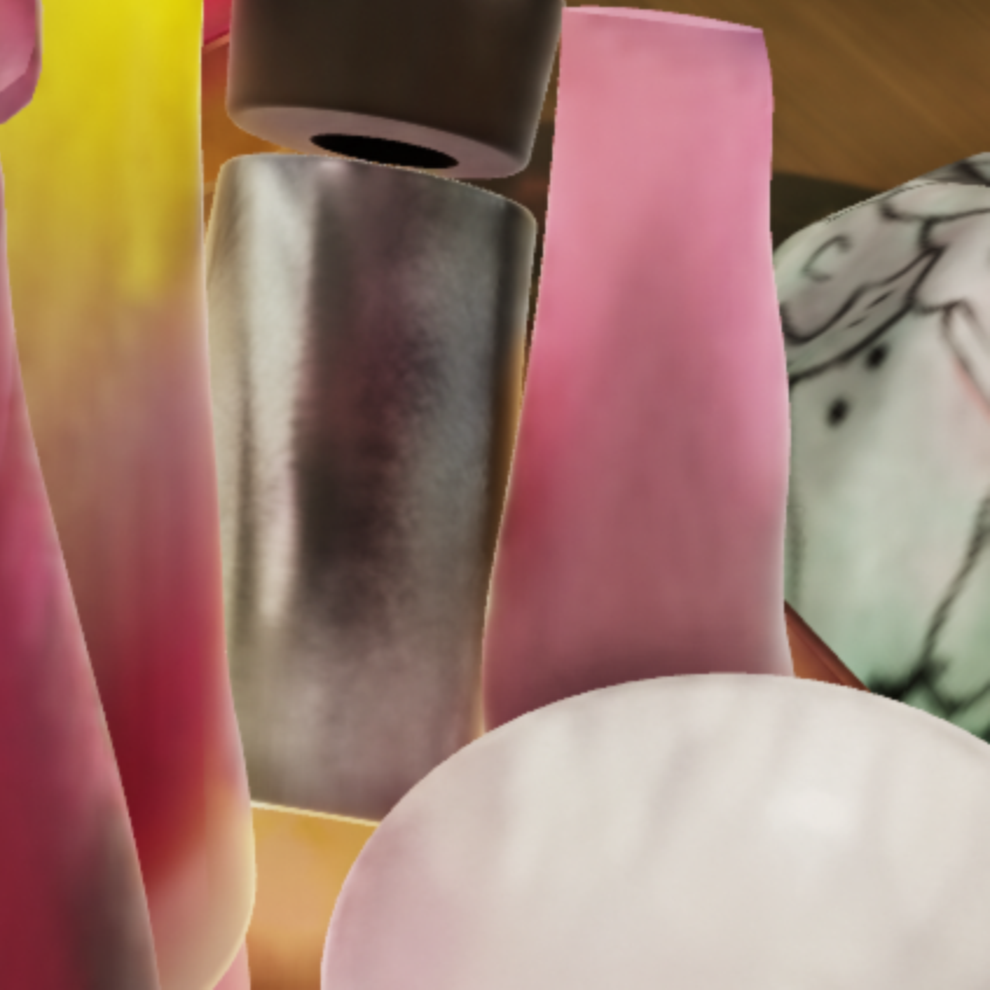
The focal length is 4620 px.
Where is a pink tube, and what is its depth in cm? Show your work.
Position in the image: (612, 513)
Edge pixels: (526, 370), (786, 370)
Span in pixels = 786 - 526 = 260 px
Physical span ≈ 2.5 cm
Distance from the camera = focal length · physical span / span in pixels = 4620 · 2.5 / 260 = 44.4 cm
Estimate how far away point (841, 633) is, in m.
0.535
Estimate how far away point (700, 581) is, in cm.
44.6
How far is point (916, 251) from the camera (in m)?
0.565
